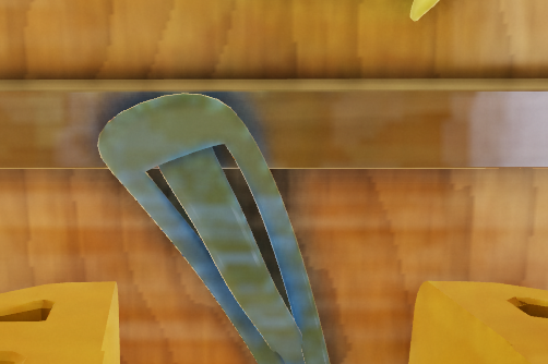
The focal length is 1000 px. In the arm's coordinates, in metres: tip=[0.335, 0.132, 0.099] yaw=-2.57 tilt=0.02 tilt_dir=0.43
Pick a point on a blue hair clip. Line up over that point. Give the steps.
Blue hair clip: at (171, 144)
Spot straight below the gripper: (247, 174)
Error right in the picture ≈ -0.007 m
Error up in the picture ≈ 0.006 m
Picture right, in the arm's axes = (cos(yaw), sin(yaw)) = (cos(-2.57), sin(-2.57)) = (-0.841, -0.541)
Picture up, in the arm's axes = (-sin(yaw), cos(yaw)) = (0.541, -0.841)
Move = error right * picture right + error up * picture up = -0.007 * (-0.841, -0.541) + 0.006 * (0.541, -0.841) = (0.009, -0.001) m
Target = tip + move = (0.335, 0.132) + (0.009, -0.001) = (0.344, 0.131) m
Distance to move = sqrt(0.009^2 + (-0.001)^2) = 0.009 m
Lined up to begin with (within 0.02 m)? 0.009 < 0.02, so yes
